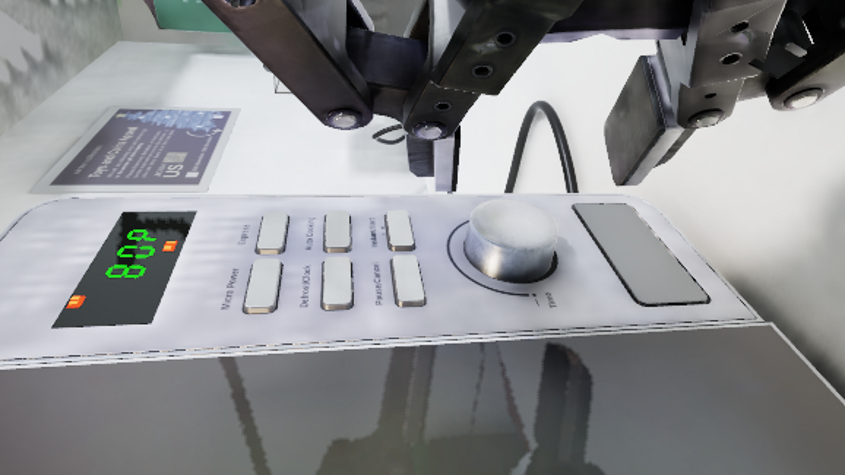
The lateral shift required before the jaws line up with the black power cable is 4.6 cm to the right.
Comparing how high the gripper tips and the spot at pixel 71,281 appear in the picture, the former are higher.
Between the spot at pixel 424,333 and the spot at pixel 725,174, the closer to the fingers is the spot at pixel 424,333.
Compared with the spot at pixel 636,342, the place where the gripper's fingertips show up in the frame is higher.
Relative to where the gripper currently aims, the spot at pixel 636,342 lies 2.9 cm to the right and 5.2 cm down.
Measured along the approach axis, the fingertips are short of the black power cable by 15.3 cm.
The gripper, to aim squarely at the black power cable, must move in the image up.
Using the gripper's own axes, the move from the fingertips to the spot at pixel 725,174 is 8.0 cm to the right, 1.2 cm up and 3.4 cm forward.
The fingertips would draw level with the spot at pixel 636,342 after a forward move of 1.0 cm.
